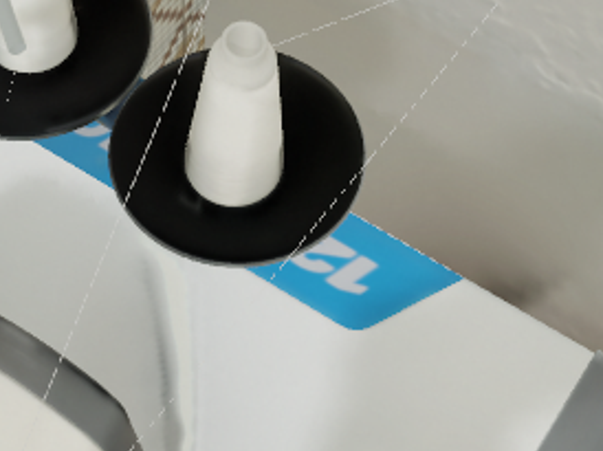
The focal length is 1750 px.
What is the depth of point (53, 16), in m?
0.892
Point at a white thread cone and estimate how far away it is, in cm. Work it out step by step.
Position in the image: (243, 71)
Edge pixels: (193, 114), (281, 114)
Apparent span = 281 - 193 = 88 px
Actual span ≈ 4.2 cm
Distance from the camera = focal length · actual span / apparent span = 1750 · 4.2 / 88 = 83.5 cm
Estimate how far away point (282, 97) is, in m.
0.922
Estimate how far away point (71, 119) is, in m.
0.904
